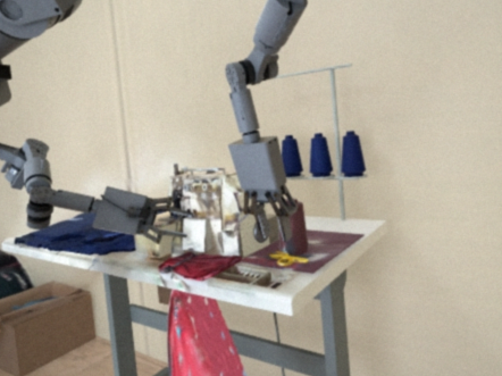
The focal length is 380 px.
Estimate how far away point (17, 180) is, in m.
1.06
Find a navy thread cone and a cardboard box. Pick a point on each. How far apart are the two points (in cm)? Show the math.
Navy thread cone: at (318, 144), depth ≈ 117.5 cm
Cardboard box: at (17, 356), depth ≈ 181.5 cm
Gap in the image plane ≈ 173.2 cm
Depth gap = 181.5 − 117.5 = 64.0 cm
Total distance = √(gap in the image plane² + depth gap²) = √(173.2² + 64.0²) = 184.6 cm
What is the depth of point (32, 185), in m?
0.93
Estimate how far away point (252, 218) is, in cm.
95.0
